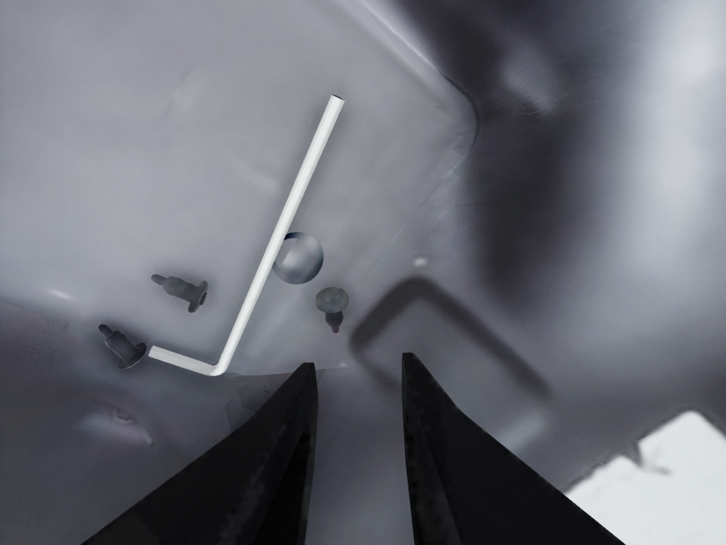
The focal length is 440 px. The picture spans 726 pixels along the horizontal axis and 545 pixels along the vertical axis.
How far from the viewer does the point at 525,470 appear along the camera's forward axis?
59 millimetres

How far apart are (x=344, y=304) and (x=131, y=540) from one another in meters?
0.096

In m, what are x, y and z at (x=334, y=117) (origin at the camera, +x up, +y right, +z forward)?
(0.042, -0.008, 0.119)

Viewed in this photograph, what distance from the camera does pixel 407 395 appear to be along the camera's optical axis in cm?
9.3

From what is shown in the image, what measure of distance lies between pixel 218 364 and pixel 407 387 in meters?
0.097

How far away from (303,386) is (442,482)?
46 millimetres

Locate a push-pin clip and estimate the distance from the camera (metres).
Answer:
(331, 296), 0.144 metres

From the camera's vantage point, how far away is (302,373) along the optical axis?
0.104 meters

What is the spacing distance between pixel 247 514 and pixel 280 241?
0.292ft

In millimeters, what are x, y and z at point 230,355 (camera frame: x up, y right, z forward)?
(-31, -49, 163)

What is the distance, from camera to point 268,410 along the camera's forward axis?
8.5 cm

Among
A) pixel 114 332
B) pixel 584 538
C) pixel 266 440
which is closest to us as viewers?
pixel 584 538

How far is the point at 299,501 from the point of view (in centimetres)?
9.5

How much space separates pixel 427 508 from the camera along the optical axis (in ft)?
0.296

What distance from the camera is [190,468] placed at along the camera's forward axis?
66mm

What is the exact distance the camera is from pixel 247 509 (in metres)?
0.061

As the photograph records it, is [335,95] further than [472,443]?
Yes

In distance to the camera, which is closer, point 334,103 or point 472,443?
point 472,443
